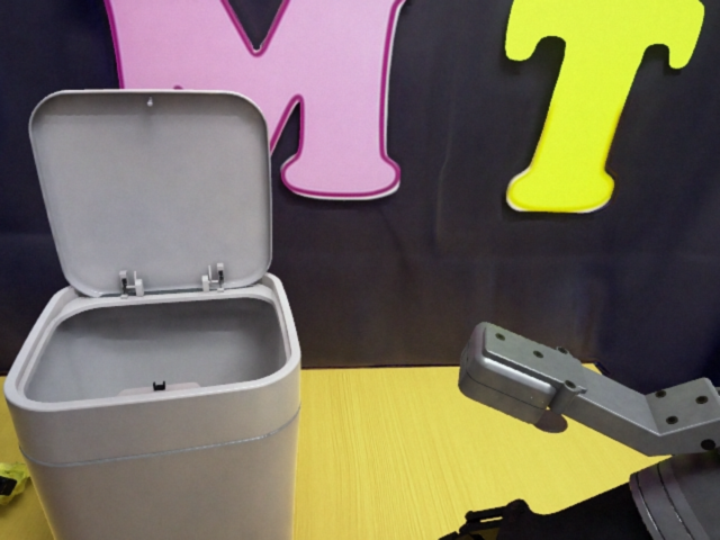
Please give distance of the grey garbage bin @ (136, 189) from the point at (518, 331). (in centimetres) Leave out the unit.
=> 65.8
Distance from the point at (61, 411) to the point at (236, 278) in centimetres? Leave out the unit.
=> 24.2
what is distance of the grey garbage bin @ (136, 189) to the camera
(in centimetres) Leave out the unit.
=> 51.3
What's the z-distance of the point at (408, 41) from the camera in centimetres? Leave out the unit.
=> 63.7
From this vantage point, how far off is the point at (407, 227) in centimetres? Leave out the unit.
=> 76.7
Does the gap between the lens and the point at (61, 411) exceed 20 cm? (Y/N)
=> Y
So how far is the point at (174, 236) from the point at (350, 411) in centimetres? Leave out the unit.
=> 42.2
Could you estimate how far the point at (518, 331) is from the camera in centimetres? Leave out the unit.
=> 92.4
